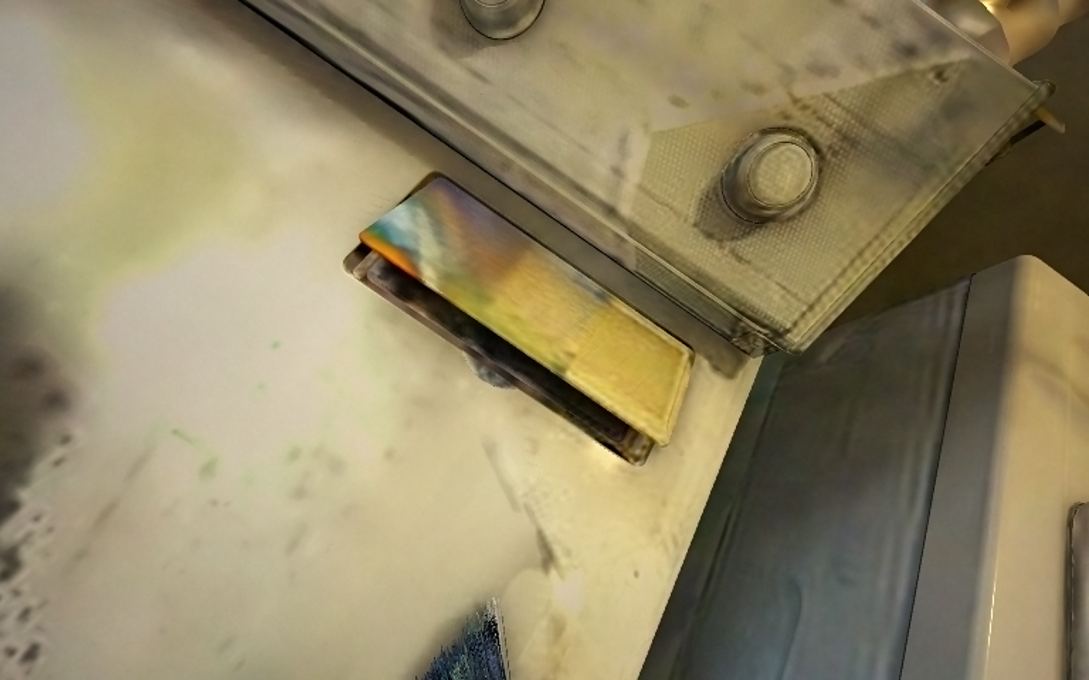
<question>real length of the yellow rectangular block, in cm? Return JSON.</question>
<answer>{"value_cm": 21.5}</answer>
<question>Report the depth value at the yellow rectangular block. [cm] Return JSON.</question>
<answer>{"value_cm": 27.9}</answer>
<question>distance from the knob at (779, 174) to the yellow rectangular block at (609, 339), in cm? Return JSON.</question>
<answer>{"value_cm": 12.8}</answer>
